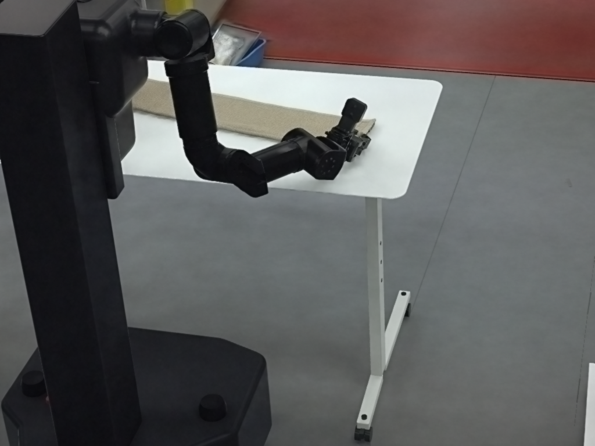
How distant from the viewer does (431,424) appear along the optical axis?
3968 mm

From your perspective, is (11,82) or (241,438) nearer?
(11,82)

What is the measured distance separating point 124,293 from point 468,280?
1.071 metres

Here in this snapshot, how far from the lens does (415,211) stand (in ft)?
15.959

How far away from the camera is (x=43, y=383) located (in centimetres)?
364.5

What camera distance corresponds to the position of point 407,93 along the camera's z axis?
3902 millimetres

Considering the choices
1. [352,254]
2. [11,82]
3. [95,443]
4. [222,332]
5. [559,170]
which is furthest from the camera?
[559,170]

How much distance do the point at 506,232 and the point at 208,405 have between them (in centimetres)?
155.4

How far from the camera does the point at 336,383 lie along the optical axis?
4.136 meters

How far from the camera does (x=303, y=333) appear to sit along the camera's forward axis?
4338mm

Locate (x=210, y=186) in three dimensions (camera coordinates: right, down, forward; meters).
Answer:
(-0.302, -0.126, 5.064)

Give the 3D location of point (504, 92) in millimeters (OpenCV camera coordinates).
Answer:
(784, -494, 5518)

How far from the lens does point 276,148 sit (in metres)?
3.295

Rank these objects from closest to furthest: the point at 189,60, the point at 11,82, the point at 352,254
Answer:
the point at 11,82, the point at 189,60, the point at 352,254

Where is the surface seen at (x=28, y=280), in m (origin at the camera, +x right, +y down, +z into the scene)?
(-0.583, 0.125, 3.154)

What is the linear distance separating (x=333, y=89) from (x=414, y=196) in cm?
107.6

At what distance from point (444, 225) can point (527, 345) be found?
0.677m

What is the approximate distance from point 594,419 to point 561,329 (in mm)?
533

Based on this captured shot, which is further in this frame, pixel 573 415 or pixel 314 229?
pixel 314 229

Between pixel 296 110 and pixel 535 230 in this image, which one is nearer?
pixel 296 110

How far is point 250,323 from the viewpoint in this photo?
172.95 inches

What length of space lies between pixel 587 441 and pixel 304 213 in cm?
148.6

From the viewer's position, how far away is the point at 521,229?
4740mm
